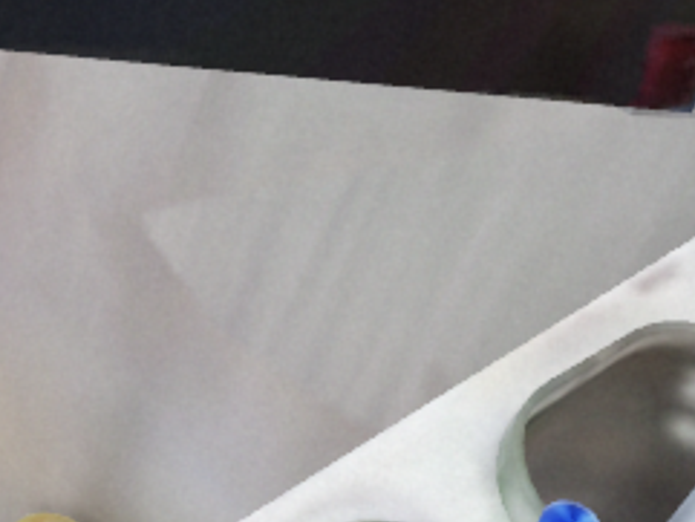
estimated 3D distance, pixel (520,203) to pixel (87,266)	16.2 centimetres
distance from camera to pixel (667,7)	13.4 centimetres
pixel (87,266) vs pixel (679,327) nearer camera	pixel (679,327)
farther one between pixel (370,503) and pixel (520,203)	pixel (520,203)
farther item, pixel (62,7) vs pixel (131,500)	pixel (131,500)
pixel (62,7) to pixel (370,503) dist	13.7 centimetres
